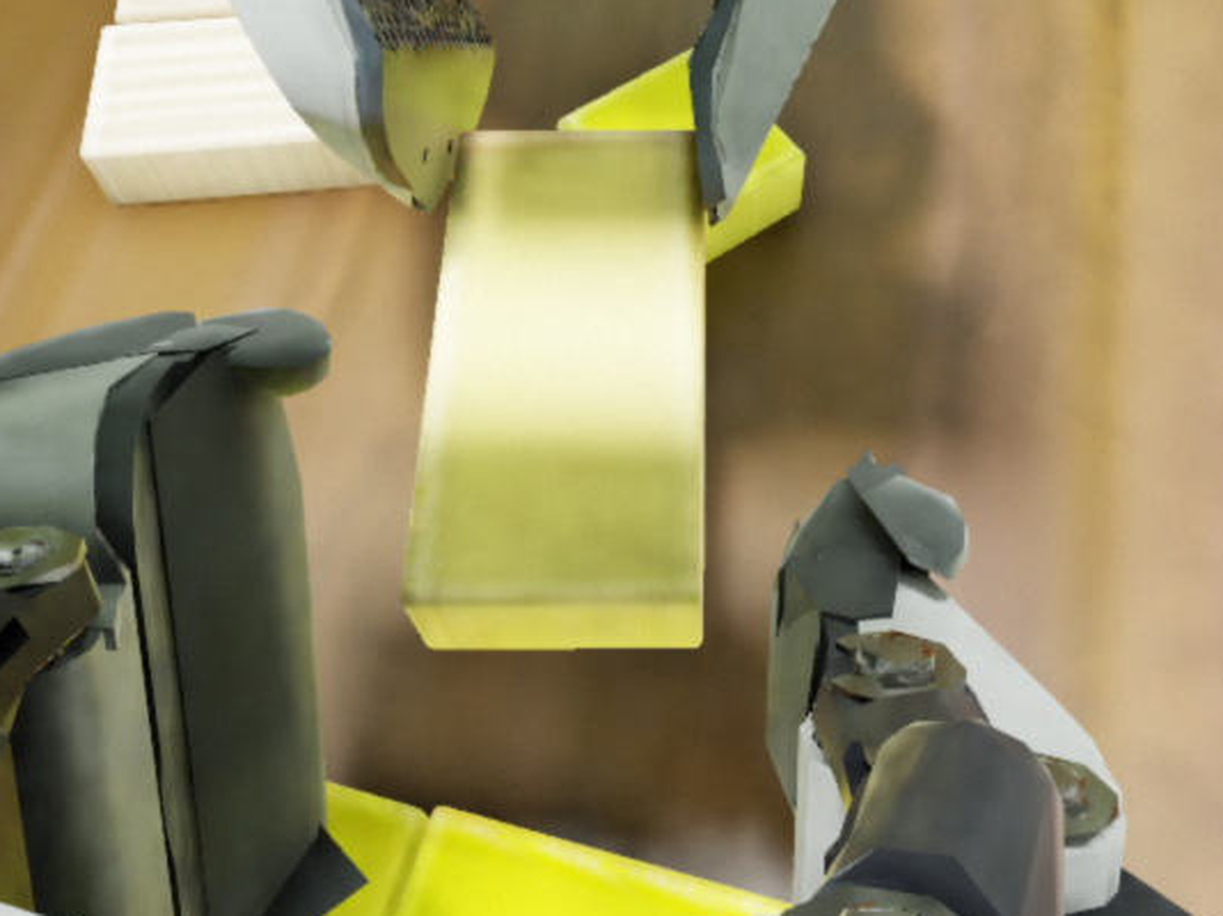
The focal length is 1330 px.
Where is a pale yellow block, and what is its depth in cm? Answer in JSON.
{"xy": [539, 337], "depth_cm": 14.5}
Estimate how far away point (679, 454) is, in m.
0.137
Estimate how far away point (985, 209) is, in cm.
23.1
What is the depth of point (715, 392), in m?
0.212
